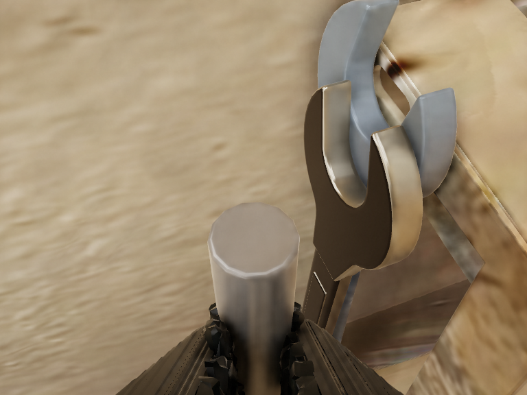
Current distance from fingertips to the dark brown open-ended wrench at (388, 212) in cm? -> 2.8 cm
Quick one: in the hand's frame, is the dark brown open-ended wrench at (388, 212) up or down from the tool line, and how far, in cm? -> up by 1.7 cm
